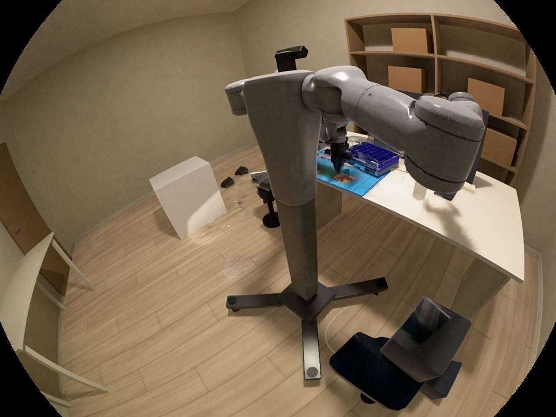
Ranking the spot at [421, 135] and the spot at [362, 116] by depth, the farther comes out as the spot at [362, 116].
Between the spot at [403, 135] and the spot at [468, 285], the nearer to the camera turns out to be the spot at [403, 135].
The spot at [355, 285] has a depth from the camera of 1.179 m.
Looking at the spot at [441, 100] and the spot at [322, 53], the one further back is the spot at [322, 53].
